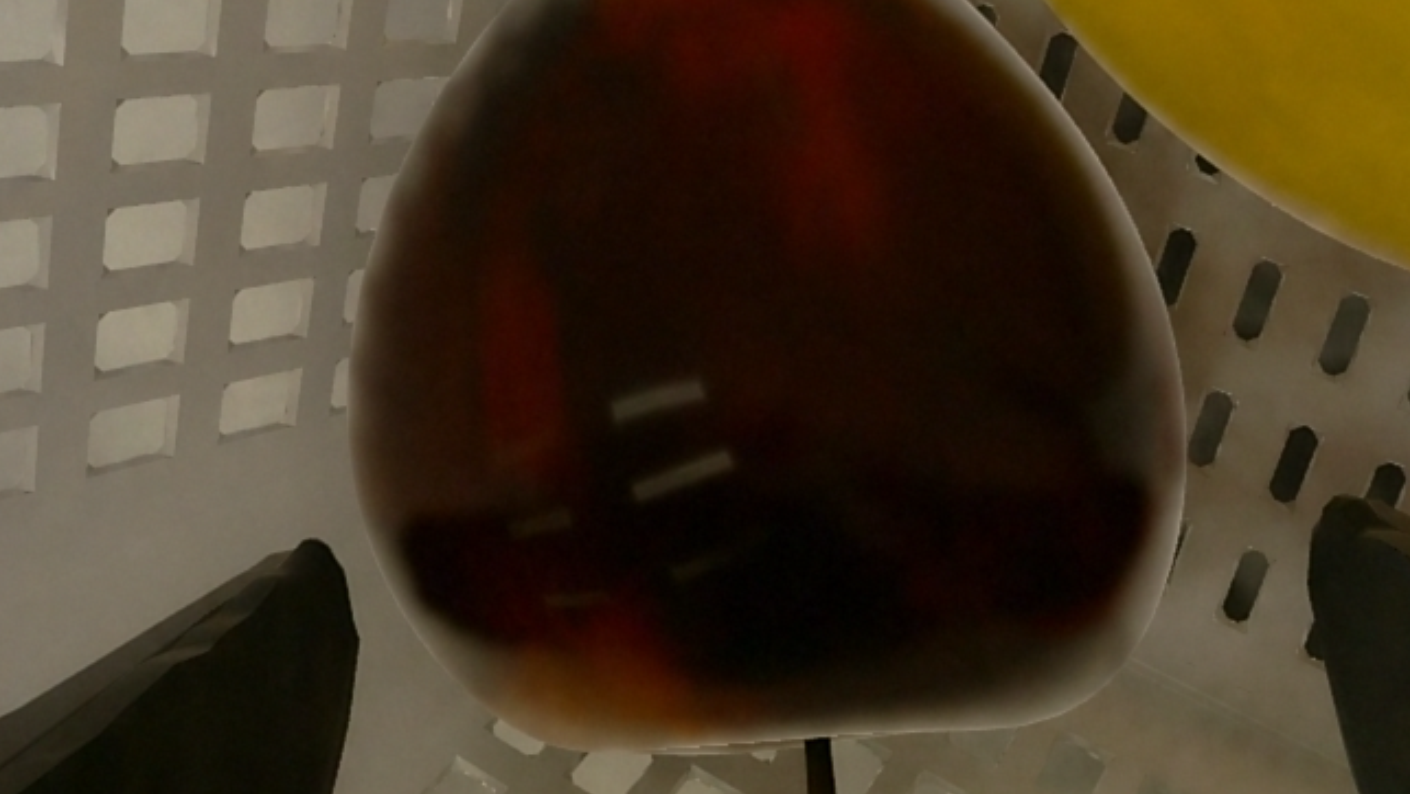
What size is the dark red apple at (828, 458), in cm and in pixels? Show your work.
Physical span ~ 7.5 cm
Edges: (449, 80), (1075, 705)
Span in pixels = sqrt((1075 - 449)**2 + (705 - 80)**2) = 885 px
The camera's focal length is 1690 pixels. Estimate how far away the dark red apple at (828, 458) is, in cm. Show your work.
Distance from the camera = focal length * physical span / span in pixels = 1690 * 7.5 / 885 = 14.3 cm
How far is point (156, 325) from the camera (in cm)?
27.0
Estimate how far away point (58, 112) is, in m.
0.144
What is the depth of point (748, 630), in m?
0.128
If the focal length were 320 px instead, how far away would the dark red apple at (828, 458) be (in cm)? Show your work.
Distance from the camera = focal length * physical span / span in pixels = 320 * 7.5 / 885 = 2.7 cm
